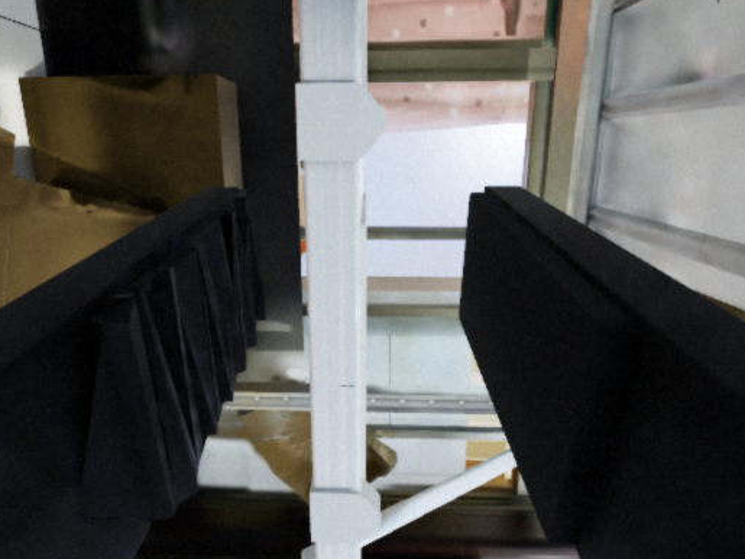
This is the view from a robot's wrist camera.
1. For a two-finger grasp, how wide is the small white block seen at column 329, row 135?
7.2 cm.
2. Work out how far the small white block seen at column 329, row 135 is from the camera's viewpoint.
33.2 cm.
